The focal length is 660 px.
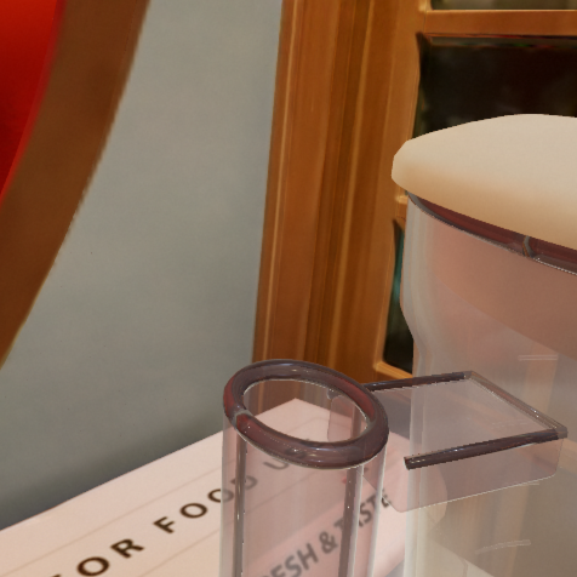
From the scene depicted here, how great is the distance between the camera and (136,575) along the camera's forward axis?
0.37m

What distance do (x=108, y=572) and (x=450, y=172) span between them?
14.28 inches

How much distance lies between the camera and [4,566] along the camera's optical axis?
1.247 feet

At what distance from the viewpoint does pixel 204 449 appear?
515mm

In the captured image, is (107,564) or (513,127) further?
(107,564)

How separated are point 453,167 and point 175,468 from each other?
44.4cm

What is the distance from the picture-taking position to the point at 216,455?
50.6 centimetres

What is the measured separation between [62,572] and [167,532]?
2.49 inches

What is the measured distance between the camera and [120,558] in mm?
389

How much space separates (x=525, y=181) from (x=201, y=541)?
380 millimetres

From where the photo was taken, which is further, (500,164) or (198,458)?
(198,458)

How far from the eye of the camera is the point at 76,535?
410mm

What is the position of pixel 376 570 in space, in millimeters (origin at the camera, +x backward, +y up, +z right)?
(-439, -185, 58)

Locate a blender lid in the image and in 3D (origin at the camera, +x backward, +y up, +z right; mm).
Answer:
[561,165], at (-68, 13, 29)

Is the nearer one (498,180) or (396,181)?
(498,180)

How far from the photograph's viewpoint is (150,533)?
411 mm

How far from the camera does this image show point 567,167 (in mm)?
67

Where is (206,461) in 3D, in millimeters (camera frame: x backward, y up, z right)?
(-497, -127, -60)
